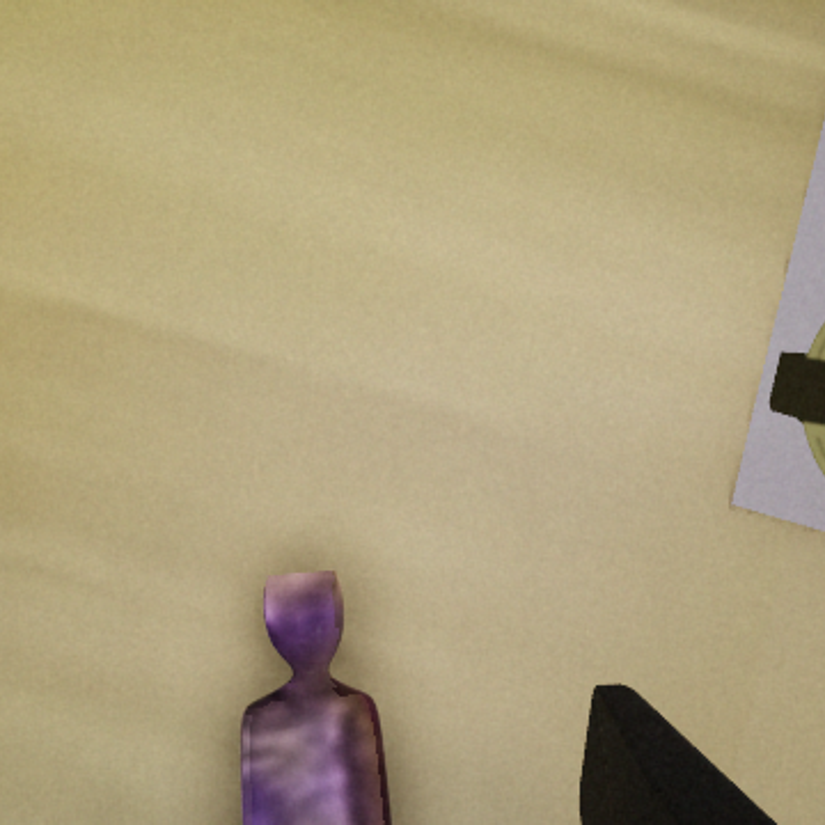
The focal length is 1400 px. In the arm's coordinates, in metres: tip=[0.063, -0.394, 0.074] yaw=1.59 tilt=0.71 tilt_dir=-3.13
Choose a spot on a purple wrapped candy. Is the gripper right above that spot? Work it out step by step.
Purple wrapped candy: pixel (321, 734)
Where the gripper would land: (278, 704)
Error right in the picture ≈ 0.006 m
Error up in the picture ≈ -0.005 m
Picture right, in the arm's axes = (cos(yaw), sin(yaw)) = (cos(1.59), sin(1.59)) = (-0.019, 1.000)
Picture up, in the arm's axes = (-sin(yaw), cos(yaw)) = (-1.000, -0.019)
Move = error right · picture right + error up · picture up = 0.006 · (-0.019, 1.000) + (-0.005) · (-1.000, -0.019) = (0.005, 0.006) m
Goal = tip + move = (0.063, -0.394) + (0.005, 0.006) = (0.068, -0.388) m
Distance to move = √(0.005² + 0.006²) = 0.008 m
Lined up (within 0.02 m)? 0.008 < 0.02, so yes
